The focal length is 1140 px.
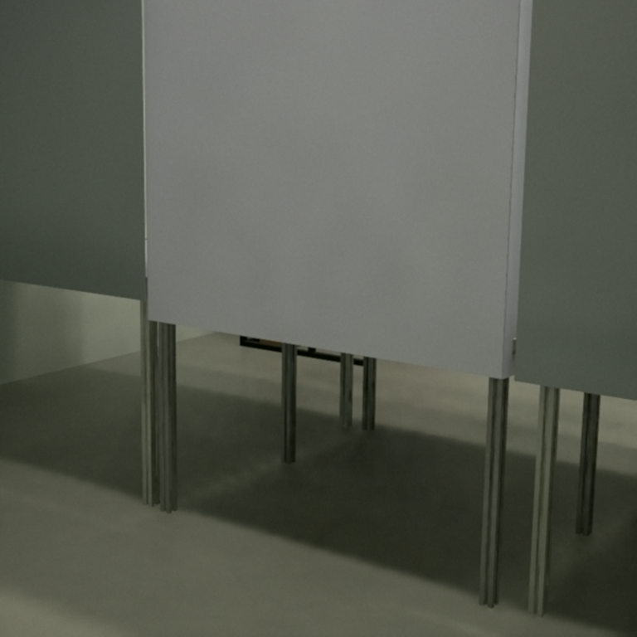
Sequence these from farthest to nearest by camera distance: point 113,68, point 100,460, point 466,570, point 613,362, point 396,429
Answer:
point 396,429, point 100,460, point 113,68, point 466,570, point 613,362

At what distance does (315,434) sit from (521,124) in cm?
208.3

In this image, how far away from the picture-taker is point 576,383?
2725mm

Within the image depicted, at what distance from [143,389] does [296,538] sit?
0.690m

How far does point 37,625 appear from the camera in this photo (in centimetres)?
285.5

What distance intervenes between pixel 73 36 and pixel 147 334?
0.950m

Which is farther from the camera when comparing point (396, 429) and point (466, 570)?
point (396, 429)

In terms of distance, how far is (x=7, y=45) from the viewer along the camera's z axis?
3697 millimetres

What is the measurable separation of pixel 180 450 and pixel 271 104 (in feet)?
5.395

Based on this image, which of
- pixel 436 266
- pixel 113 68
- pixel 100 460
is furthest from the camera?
pixel 100 460

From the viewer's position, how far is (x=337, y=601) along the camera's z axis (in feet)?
9.905

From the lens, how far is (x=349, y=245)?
119.92 inches

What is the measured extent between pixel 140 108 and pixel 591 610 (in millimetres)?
1920

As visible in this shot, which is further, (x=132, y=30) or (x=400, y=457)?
(x=400, y=457)

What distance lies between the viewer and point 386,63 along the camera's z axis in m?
2.900

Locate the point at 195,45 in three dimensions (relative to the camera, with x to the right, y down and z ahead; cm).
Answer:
(-35.3, -78.3, 326.0)

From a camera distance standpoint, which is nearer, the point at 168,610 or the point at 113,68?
the point at 168,610

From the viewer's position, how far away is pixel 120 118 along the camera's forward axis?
11.349ft

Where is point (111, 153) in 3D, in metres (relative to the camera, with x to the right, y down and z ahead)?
(-0.637, -0.506, 3.502)

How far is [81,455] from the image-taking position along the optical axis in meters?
4.221

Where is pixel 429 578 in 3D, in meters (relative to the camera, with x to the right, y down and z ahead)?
(0.309, 0.725, 3.176)

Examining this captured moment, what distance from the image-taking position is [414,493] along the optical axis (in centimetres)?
386.3

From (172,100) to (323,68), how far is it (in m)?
0.550
